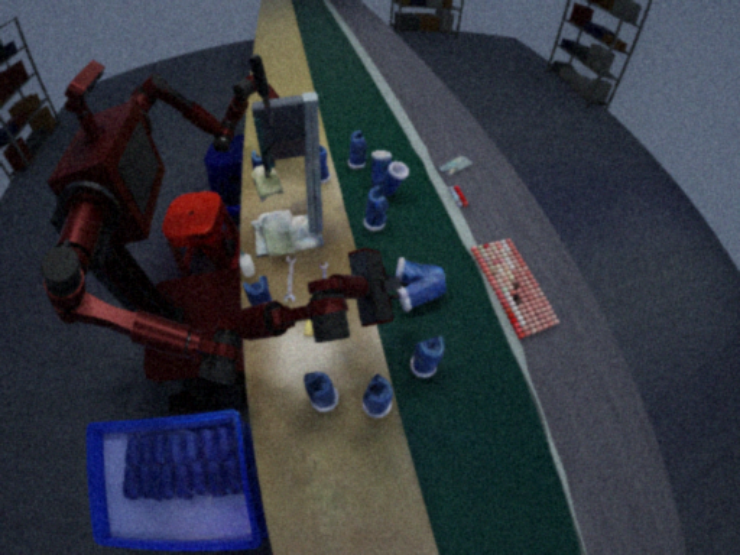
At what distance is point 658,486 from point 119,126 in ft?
5.99

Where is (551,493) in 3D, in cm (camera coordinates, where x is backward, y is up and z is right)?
(-72.5, -57.0, 47.8)

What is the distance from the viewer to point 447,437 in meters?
0.82

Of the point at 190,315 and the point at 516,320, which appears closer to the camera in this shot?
the point at 516,320

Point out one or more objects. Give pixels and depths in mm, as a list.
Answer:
- press (302, 112): 768 mm
- blue plastic crate (139, 425): 1031 mm
- red stool (204, 213): 1658 mm

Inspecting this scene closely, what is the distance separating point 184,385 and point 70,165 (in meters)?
1.21

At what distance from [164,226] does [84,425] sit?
126.1 cm

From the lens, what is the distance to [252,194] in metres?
1.26

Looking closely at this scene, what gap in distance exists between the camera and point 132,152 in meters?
0.73

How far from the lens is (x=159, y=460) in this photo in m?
0.99

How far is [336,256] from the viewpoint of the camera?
1.11 meters

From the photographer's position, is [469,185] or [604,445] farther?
[469,185]

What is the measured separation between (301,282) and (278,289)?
0.241ft

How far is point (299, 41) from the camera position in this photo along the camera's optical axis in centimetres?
224.7

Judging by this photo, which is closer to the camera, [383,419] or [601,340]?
[383,419]

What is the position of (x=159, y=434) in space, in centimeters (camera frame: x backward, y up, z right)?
(-108.8, -59.7, -80.0)

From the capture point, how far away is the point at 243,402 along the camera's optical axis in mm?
1466

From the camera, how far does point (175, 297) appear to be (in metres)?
1.55
